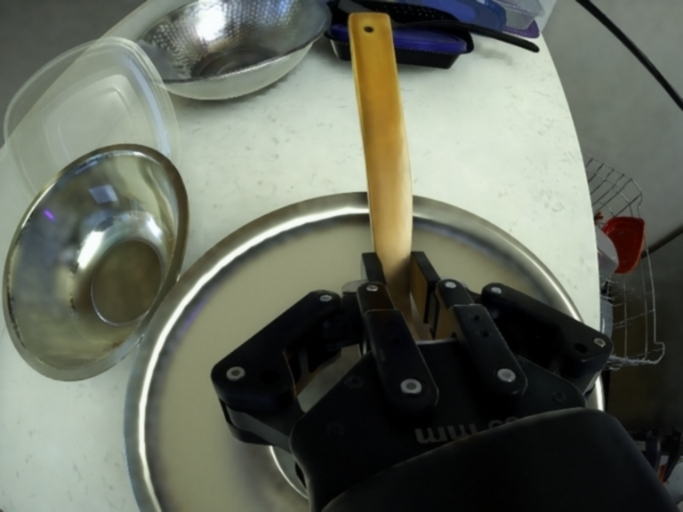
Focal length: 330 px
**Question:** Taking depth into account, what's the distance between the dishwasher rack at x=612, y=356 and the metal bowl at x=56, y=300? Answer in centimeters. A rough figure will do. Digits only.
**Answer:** 82

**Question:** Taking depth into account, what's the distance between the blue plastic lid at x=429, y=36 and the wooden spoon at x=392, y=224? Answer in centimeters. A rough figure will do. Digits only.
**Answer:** 35

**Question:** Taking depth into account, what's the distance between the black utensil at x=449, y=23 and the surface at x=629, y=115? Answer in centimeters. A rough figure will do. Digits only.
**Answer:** 66

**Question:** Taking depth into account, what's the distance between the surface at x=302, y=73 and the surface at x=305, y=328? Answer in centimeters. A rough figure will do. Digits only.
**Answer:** 39

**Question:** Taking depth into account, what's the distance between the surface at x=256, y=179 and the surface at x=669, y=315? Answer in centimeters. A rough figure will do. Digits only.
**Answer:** 142

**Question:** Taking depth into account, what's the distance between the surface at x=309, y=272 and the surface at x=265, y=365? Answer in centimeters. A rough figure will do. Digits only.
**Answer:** 13

